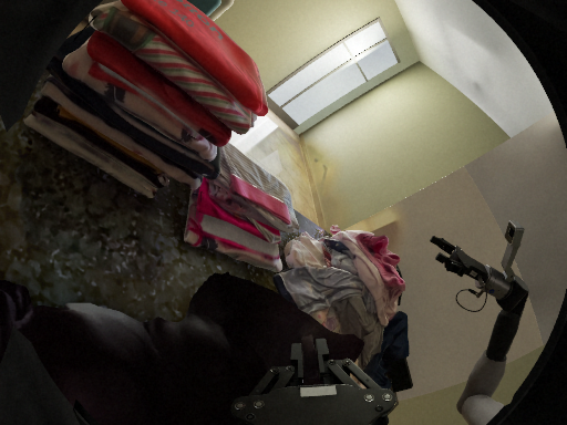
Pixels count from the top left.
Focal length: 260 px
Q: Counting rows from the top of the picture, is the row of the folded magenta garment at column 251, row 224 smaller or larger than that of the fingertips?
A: smaller
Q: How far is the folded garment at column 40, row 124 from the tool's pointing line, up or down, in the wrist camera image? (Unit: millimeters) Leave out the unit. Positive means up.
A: 209
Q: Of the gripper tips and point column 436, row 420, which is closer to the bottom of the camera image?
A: point column 436, row 420
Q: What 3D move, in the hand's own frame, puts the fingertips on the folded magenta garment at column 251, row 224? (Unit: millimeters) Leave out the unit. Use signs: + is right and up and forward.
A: (-86, 32, 301)
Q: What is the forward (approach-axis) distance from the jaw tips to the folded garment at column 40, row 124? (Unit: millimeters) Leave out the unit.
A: 64
